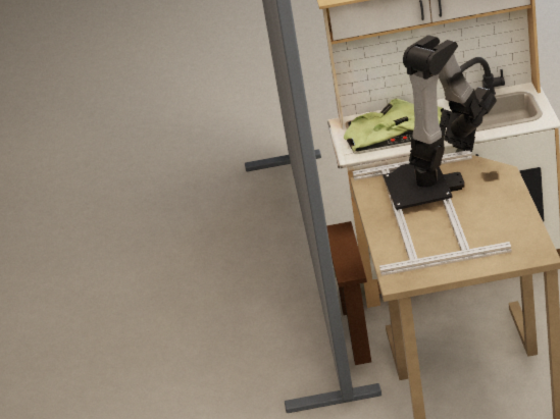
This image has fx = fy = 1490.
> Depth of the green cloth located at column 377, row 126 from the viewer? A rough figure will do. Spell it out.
four hundred forty-three centimetres
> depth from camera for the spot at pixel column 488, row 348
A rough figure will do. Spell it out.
four hundred thirty-seven centimetres
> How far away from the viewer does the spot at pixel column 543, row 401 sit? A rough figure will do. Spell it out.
four hundred fifteen centimetres
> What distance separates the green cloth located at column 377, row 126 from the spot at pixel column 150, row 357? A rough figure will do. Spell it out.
one hundred centimetres
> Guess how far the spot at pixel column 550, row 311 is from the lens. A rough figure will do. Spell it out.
three hundred eighty-three centimetres
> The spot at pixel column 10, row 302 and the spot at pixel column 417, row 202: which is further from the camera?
the spot at pixel column 10, row 302
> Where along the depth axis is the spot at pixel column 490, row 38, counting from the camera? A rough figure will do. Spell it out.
four hundred forty-eight centimetres
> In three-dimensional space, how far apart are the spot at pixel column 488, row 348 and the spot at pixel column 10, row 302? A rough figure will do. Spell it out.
one hundred sixty-one centimetres
